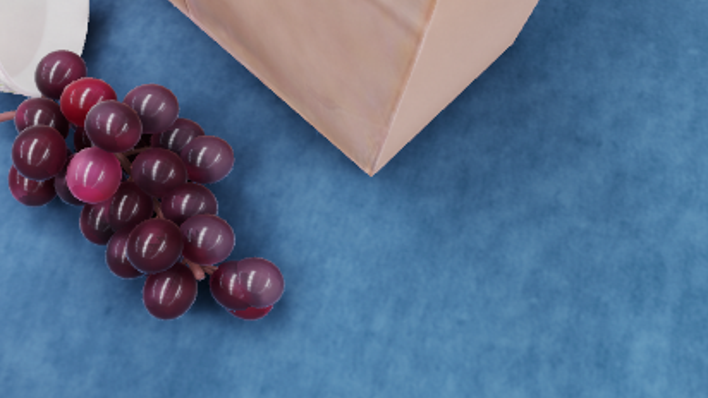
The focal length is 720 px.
1. How far from the camera would you say the dark red grapes at pixel x=107, y=139 is? Give it in inches. Digits only.
10.9
2. Which one is more in the foreground, point x=679, y=72 or point x=385, y=373?
point x=385, y=373
3. Quick check: how far is the dark red grapes at pixel x=107, y=139 from point x=547, y=76? Give it in inches. Digits only.
8.5
4. Please give distance of point x=679, y=72 from point x=385, y=373. Give it in inches. Digits only.
8.7
5. Depth estimate for point x=547, y=76, please. Give it in inches. Digits only.
14.5
6. Report the depth value at point x=586, y=24. Give it in inches. Digits only.
15.1
7. quick q: point x=638, y=273 under 6 inches from the cam?
no
